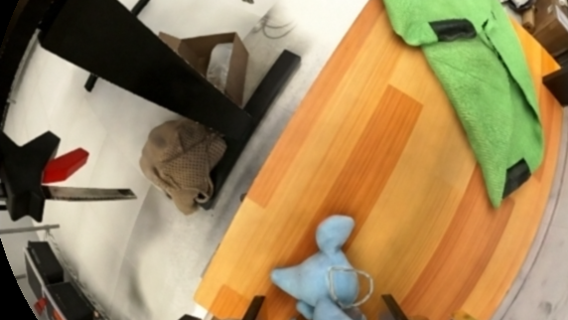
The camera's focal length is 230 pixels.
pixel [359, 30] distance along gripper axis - 9 mm.
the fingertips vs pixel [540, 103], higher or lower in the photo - Lower.
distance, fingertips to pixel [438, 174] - 117 mm.
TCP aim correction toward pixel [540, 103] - Right: 223 mm and up: 145 mm.
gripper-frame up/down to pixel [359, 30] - Up: 194 mm.
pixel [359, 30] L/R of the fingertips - Right.
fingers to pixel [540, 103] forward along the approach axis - 6 mm.
